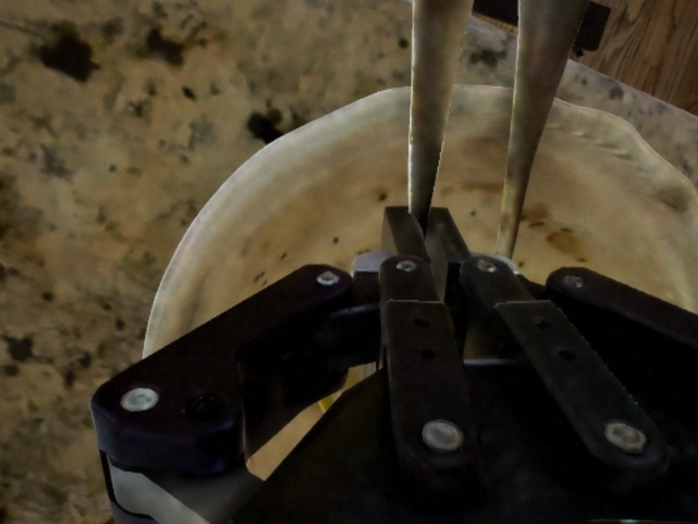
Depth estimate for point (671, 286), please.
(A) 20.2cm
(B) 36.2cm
A
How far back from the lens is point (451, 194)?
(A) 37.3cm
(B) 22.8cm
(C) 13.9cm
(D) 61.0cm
B
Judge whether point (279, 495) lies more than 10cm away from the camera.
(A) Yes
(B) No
B
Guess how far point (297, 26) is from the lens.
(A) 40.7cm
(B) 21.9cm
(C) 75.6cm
B
